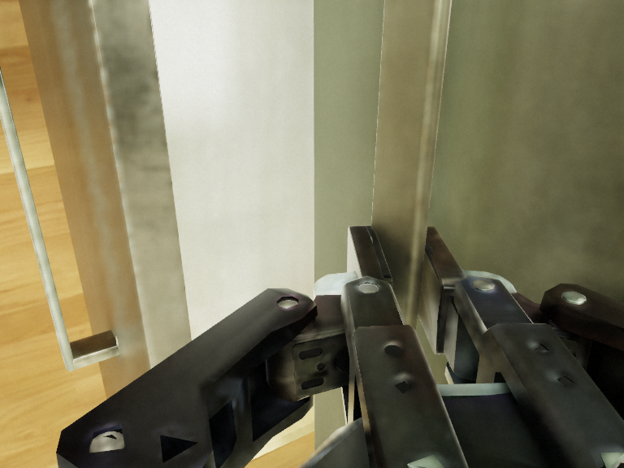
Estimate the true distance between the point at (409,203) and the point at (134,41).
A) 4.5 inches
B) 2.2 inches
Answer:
A
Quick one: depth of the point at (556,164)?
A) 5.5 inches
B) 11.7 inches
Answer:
A
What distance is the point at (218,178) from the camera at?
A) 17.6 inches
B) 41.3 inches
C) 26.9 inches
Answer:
A
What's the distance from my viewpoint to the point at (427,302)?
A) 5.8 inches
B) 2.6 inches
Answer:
A
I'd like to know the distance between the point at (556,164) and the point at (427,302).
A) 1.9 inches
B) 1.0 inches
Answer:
A
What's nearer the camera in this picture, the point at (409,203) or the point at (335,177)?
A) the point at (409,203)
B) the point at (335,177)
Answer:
A
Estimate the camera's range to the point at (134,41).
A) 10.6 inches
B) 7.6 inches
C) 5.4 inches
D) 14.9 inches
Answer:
B
